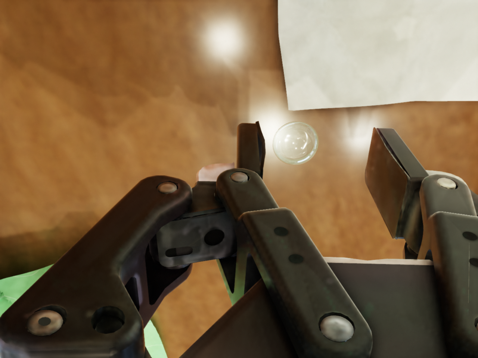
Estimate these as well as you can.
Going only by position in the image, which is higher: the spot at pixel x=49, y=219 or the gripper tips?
the gripper tips
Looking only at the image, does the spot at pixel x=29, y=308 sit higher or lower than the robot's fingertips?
lower
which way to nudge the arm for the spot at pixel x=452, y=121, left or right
right
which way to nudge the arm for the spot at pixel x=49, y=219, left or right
left
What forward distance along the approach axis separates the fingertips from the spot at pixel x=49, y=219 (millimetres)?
roughly 14 millimetres
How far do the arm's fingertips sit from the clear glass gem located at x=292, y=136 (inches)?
roughly 0.4 inches
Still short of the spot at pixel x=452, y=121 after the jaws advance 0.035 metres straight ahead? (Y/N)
N
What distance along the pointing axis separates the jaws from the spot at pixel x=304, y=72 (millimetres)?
roughly 11 millimetres
